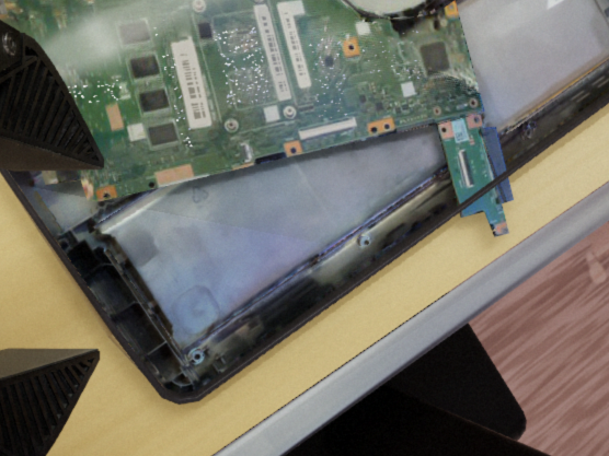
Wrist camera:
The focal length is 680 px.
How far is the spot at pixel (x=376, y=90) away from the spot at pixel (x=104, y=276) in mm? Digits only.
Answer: 155
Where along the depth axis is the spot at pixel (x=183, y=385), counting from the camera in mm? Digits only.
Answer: 306
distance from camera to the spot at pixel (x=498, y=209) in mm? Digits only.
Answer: 352
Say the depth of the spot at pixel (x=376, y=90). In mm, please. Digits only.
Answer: 332
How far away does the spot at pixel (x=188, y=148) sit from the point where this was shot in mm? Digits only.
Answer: 305
